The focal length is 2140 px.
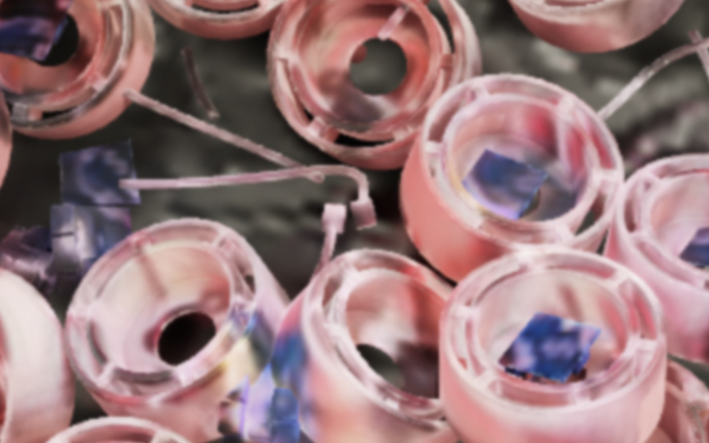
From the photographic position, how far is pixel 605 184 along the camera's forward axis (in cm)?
56.0

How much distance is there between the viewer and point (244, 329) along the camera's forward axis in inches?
21.66

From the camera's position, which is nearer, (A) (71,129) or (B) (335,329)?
(B) (335,329)

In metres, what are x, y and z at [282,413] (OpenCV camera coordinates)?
(-0.018, 0.048, 0.540)

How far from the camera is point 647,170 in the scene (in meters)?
0.559

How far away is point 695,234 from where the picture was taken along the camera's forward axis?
1.828 ft

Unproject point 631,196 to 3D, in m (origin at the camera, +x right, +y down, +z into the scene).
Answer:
(0.072, -0.007, 0.558)

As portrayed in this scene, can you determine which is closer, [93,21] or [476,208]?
[476,208]

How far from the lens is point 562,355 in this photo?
0.516m

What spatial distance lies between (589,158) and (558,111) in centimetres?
1.6

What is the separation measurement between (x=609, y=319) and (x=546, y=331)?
1.9 cm

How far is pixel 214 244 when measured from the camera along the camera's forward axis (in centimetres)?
56.0

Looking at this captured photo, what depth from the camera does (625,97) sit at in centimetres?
58.3

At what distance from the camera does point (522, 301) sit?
539mm

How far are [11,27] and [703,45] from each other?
193mm

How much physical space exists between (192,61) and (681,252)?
0.159 metres

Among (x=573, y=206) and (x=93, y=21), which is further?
(x=93, y=21)

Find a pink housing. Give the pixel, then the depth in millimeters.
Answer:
[613,311], 531 millimeters
